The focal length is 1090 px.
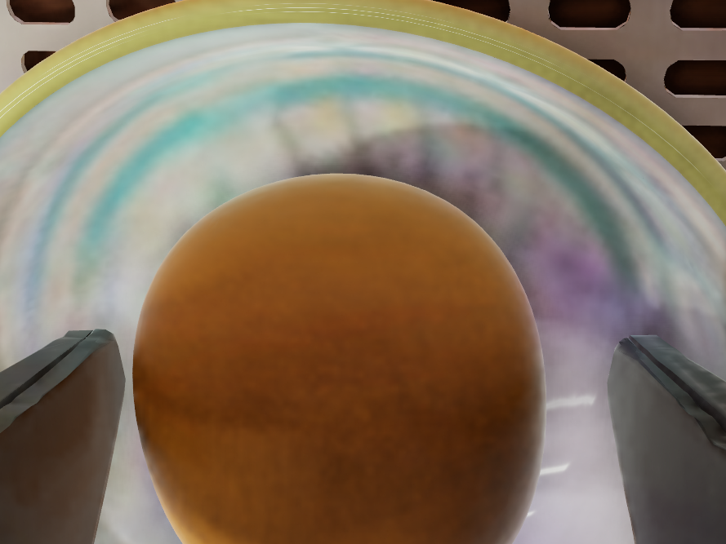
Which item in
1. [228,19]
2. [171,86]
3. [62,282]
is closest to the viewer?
[228,19]

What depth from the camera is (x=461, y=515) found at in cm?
13.1

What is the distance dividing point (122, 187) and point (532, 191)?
59mm

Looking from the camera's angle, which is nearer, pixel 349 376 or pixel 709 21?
pixel 349 376

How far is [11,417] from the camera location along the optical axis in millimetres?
111

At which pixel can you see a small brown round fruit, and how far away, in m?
(284, 341), 0.122 m

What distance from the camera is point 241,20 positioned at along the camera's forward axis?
11.5 centimetres

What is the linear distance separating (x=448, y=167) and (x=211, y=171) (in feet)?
0.113

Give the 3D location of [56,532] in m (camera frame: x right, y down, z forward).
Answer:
(-0.035, 0.030, 0.126)

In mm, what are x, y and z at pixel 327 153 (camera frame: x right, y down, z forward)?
(-5, -17, 157)

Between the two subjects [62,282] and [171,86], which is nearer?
[171,86]

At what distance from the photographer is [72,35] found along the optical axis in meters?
0.164

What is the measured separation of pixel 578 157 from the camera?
14.3 cm

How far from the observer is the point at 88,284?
16.7 cm

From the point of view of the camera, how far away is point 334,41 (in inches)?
4.84

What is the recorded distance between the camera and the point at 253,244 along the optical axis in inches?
5.09

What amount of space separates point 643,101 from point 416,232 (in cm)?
3.1

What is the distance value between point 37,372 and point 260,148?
4.8cm
